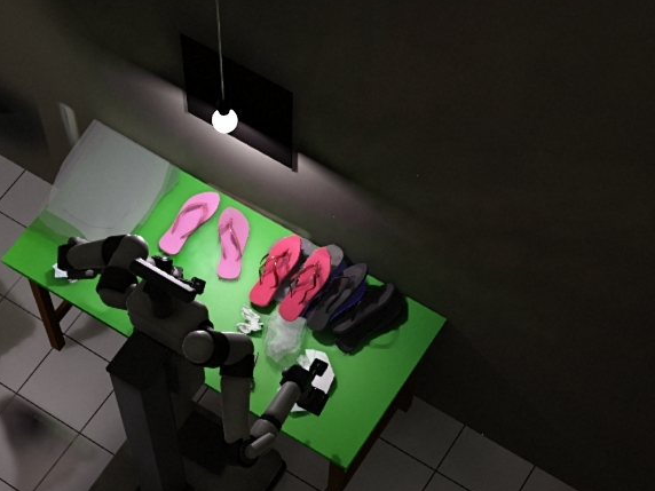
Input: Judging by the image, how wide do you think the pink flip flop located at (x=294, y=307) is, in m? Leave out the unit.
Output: 0.09
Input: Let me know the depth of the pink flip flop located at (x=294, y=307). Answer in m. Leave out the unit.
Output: 4.17
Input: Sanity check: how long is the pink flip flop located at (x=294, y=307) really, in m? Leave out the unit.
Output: 0.24
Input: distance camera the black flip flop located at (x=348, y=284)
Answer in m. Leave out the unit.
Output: 4.17
